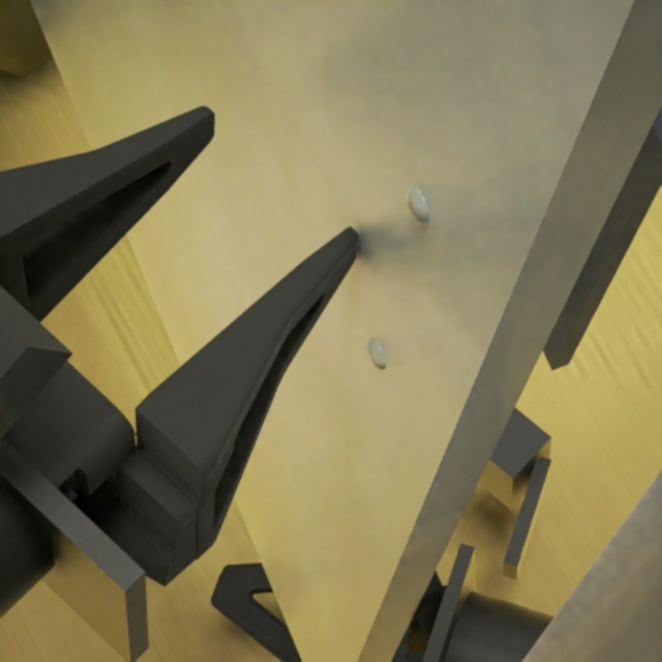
nearer to lens (point column 470, row 16 / point column 139, row 128): point column 470, row 16
camera range to point column 141, row 443: 0.494 metres
closer one (point column 283, row 535, point column 577, row 323): point column 577, row 323
point column 124, row 459 depth (from camera): 0.494 metres
point column 137, row 129 z distance from camera: 0.790 metres
measured distance point column 577, row 323 to point column 124, row 459: 0.118 metres
